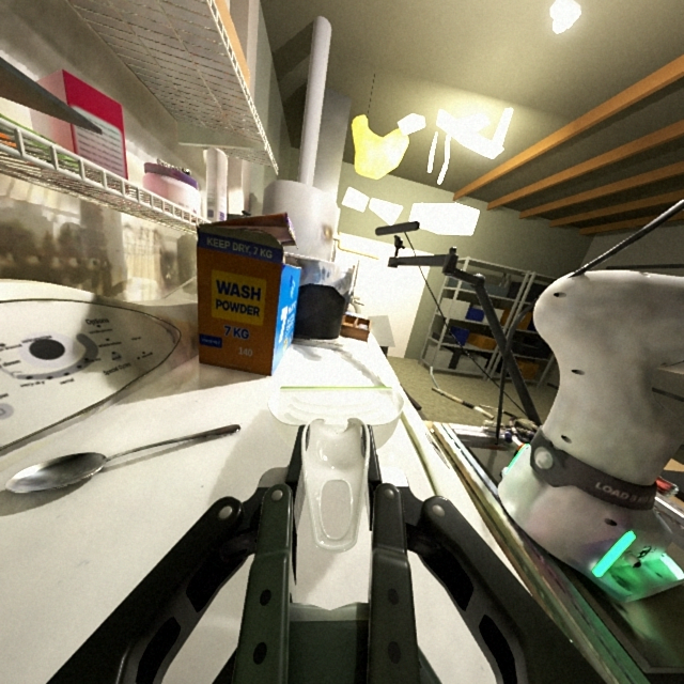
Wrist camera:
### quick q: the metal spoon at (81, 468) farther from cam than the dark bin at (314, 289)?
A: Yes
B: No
B

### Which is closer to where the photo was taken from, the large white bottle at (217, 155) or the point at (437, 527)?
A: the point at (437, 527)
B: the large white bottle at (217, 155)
A

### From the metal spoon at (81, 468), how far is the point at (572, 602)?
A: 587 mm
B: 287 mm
A

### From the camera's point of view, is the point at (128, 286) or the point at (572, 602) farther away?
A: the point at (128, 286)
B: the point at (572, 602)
A

